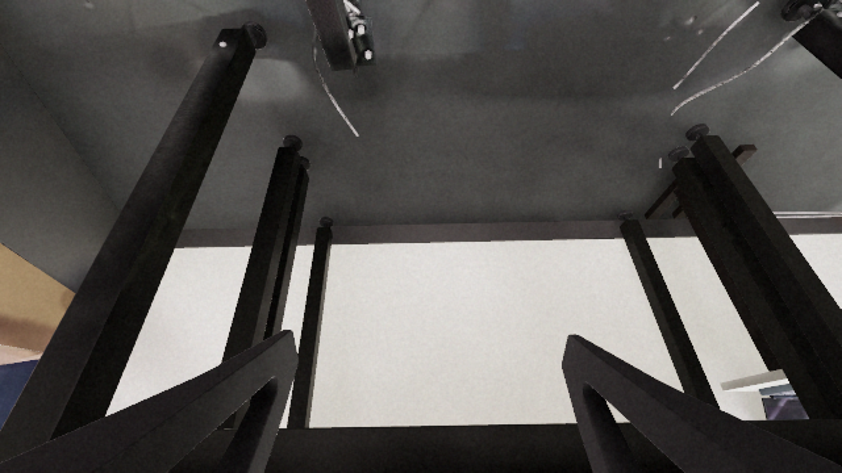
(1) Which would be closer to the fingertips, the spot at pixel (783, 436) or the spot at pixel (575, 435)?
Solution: spot at pixel (575, 435)
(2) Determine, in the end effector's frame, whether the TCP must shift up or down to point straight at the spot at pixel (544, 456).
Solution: down
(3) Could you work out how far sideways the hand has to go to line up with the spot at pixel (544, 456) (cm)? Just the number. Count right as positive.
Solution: +10.0
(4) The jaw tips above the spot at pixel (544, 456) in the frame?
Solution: yes
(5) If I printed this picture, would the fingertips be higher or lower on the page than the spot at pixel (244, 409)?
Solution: higher
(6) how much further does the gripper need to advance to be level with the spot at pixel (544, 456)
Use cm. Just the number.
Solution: 10.1
